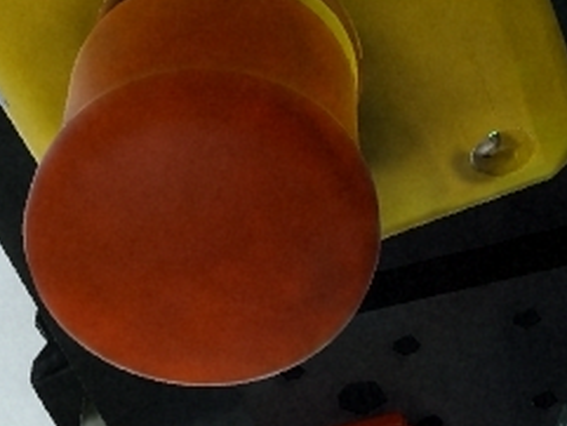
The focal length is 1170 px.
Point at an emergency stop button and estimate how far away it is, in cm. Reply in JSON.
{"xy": [271, 220], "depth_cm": 11.3}
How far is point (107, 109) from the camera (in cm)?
11.2
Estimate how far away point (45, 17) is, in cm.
15.0
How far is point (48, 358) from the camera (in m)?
0.332
